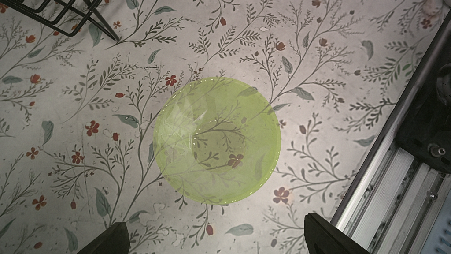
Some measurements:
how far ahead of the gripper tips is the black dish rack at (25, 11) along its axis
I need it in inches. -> Roughly 4.9 in.
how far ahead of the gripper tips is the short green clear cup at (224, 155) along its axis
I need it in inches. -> Roughly 4.1 in.
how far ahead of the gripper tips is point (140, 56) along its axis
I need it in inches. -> Roughly 7.1 in.
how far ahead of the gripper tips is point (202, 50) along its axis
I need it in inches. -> Roughly 7.2 in.
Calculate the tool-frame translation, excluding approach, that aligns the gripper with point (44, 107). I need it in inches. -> Left 7.9 in, up 0.8 in.
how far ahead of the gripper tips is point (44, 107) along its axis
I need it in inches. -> Roughly 5.8 in.
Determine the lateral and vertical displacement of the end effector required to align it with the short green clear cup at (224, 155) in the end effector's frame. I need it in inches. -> Right 0.3 in, down 0.9 in.
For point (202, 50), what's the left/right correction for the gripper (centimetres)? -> Left 1.8 cm.
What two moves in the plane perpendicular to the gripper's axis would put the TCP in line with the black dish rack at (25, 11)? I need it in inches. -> Left 6.4 in, up 4.4 in.
